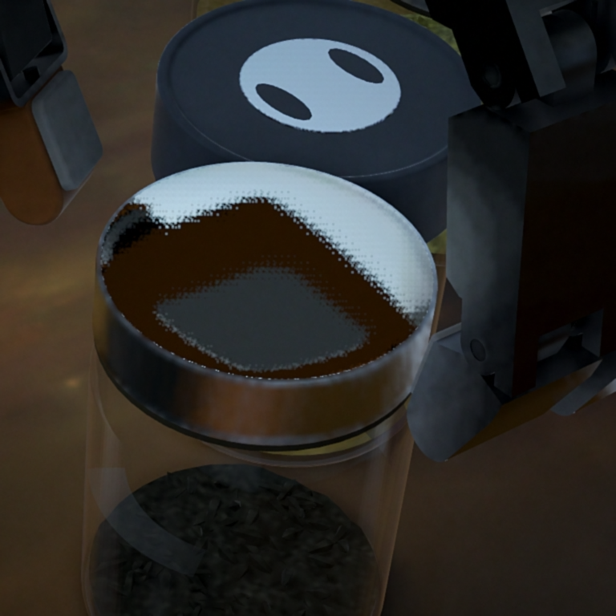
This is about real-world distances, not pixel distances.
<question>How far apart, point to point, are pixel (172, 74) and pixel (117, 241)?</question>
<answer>approx. 0.084m</answer>
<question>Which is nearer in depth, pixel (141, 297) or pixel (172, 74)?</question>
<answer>pixel (141, 297)</answer>
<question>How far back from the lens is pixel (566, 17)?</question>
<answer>approx. 0.384m</answer>
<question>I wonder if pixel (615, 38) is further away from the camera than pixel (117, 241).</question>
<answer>no</answer>
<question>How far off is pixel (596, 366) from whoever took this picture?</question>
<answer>approx. 0.432m</answer>
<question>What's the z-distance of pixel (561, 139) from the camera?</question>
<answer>approx. 0.382m</answer>
